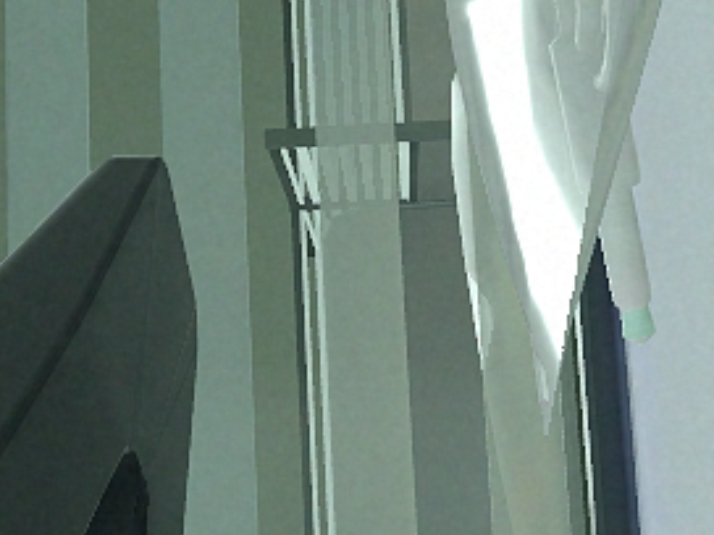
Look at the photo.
**Question:** Estimate how far from the lens pixel (11, 478) is. [mm] Number only.
**Answer:** 64

**Question:** Distance of pixel (22, 300) from the lens in mm? Number only.
**Answer:** 72

**Question:** depth from camera for pixel (675, 410)
[mm] Number only.
**Answer:** 316

**Question:** Work out whether pixel (145, 308) or pixel (654, 93) is the more distant one.
**Answer:** pixel (654, 93)

**Question:** Tell me how much more distant pixel (599, 533) is than pixel (72, 460). [mm] Number only.
**Answer:** 240

**Question:** How far is it from pixel (145, 308) over to pixel (599, 533) in mm? Number only.
**Answer:** 239

**Question:** Using depth, how far is pixel (675, 410) from pixel (11, 478) in mm? Number only.
**Answer:** 264

